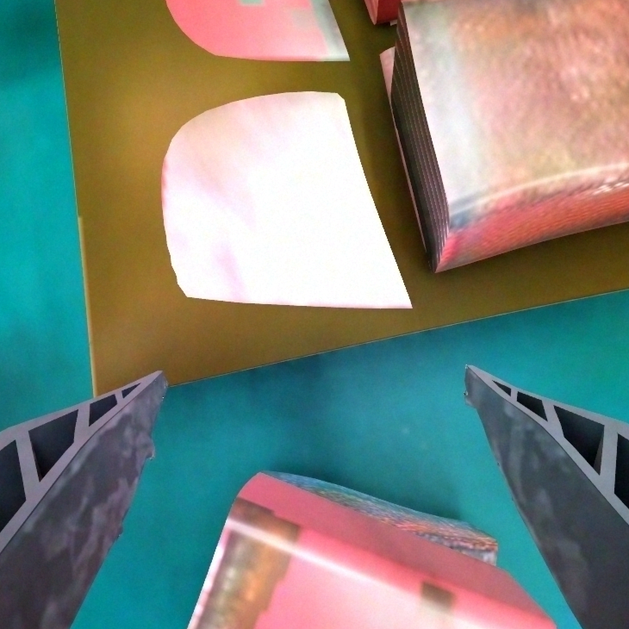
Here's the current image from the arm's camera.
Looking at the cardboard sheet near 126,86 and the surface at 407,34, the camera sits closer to the surface at 407,34.
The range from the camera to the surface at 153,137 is 287 millimetres.
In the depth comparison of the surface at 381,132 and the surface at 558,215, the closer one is the surface at 558,215.
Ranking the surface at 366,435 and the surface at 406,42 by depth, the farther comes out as the surface at 366,435.
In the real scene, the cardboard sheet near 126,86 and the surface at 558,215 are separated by 253 millimetres, point to point.
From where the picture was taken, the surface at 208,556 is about 310 millimetres away.
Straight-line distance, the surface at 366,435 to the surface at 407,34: 228 millimetres.
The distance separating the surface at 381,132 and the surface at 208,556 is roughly 280 millimetres.
